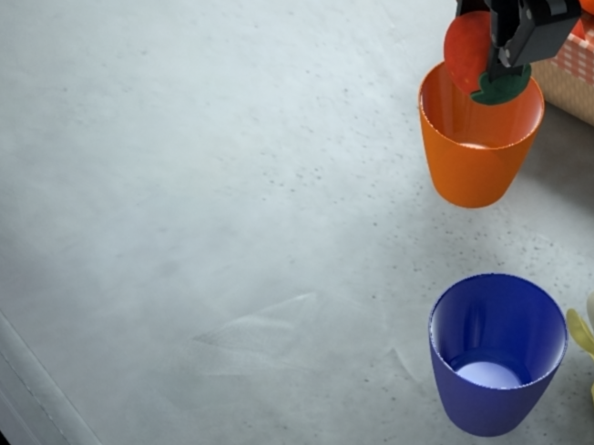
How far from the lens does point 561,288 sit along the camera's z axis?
3.291ft

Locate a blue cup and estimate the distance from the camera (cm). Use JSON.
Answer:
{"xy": [480, 375], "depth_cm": 95.5}

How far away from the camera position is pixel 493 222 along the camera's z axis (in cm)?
103.3

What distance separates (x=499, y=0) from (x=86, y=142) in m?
0.322

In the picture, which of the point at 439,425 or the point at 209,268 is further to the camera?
the point at 209,268

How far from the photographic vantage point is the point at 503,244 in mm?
1023

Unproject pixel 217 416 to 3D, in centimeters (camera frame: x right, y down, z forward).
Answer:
(-4.6, 11.3, 95.0)

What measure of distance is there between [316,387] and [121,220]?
173 mm

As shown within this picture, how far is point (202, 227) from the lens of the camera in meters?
1.030

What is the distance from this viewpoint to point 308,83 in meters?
1.101

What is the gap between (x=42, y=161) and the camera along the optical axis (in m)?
1.061

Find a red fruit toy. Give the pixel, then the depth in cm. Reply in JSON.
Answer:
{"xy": [468, 73], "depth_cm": 93.4}

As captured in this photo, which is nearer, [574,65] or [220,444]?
[220,444]

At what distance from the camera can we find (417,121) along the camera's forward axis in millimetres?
1082

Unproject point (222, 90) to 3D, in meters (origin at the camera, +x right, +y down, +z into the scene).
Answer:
(-0.050, -0.089, 1.097)

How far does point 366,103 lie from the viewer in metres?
1.091

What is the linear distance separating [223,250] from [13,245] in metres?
0.131

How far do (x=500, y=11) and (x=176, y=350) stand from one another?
0.282m
